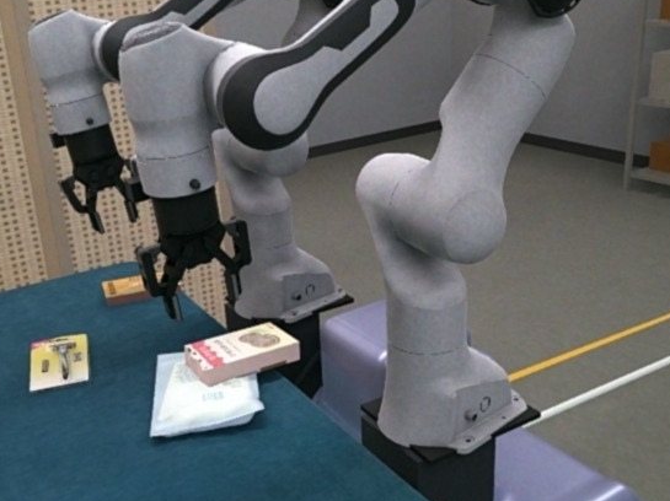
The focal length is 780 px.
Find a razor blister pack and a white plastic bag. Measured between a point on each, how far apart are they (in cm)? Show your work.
Razor blister pack: at (47, 367), depth ~ 134.4 cm
White plastic bag: at (183, 413), depth ~ 115.7 cm
Gap in the image plane ~ 27.0 cm
Depth gap = 134.4 - 115.7 = 18.7 cm
Straight-line distance = sqrt(gap in the image plane**2 + depth gap**2) = sqrt(27.0**2 + 18.7**2) = 32.8 cm
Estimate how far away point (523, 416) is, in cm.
113.0
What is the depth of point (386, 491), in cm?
100.1
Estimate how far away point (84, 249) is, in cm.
207.9
